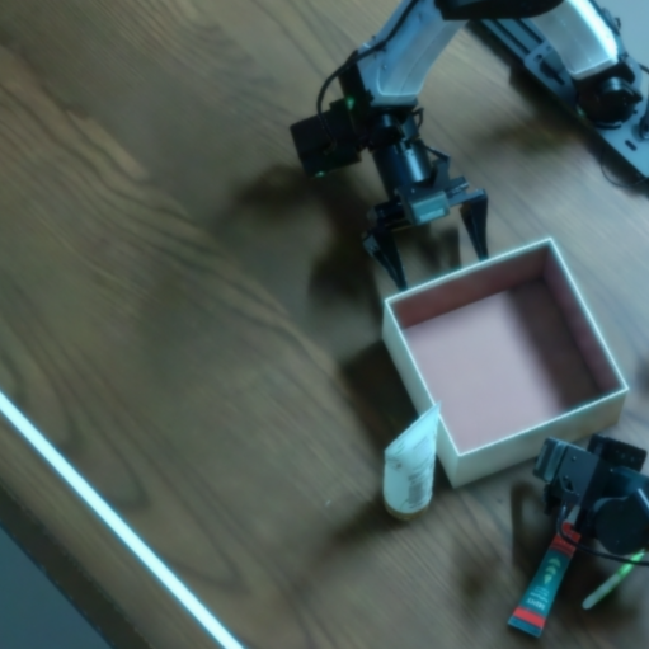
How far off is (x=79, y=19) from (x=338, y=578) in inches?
28.10

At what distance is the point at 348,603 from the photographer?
3.050 metres

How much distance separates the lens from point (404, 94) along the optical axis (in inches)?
119.96

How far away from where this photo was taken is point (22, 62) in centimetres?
330.2

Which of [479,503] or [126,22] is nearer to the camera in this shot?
[479,503]

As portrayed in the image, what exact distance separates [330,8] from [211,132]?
0.672 ft

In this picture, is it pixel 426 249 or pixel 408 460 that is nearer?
pixel 408 460

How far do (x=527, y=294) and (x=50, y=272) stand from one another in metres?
0.510

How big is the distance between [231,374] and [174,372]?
6.0cm

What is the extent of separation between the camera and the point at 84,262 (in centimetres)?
320.3

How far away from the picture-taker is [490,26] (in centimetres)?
330.8

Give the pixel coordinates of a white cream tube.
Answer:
(407, 471)

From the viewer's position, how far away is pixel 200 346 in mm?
3165

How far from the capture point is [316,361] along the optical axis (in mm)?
3160

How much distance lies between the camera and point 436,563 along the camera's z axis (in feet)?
10.070

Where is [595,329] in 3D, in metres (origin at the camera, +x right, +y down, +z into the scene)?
(0.279, 0.005, 3.084)

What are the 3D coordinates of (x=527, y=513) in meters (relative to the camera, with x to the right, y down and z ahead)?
(0.210, 0.196, 3.093)
